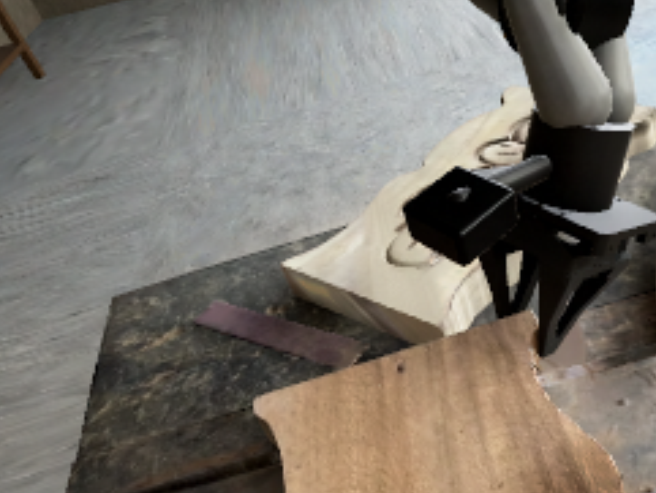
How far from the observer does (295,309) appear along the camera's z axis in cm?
62.0

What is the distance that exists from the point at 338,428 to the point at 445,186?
0.155 meters

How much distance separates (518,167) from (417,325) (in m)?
0.177

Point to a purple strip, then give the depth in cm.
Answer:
[311, 341], 57.2 cm

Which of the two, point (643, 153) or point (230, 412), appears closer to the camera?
point (230, 412)

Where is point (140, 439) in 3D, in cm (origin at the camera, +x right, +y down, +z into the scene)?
(-13.6, 15.0, 55.0)

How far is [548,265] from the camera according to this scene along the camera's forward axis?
37.7cm

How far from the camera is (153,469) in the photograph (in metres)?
0.513

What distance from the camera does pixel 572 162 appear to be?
367 millimetres

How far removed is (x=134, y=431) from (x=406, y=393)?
24.8 cm

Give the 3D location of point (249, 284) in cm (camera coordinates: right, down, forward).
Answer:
(-6.5, 4.0, 67.1)

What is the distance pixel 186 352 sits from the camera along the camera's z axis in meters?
0.619

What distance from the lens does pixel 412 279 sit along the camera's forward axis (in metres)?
0.540

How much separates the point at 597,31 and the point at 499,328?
0.178m

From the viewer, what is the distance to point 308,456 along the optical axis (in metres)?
0.397

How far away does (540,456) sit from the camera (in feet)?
1.132
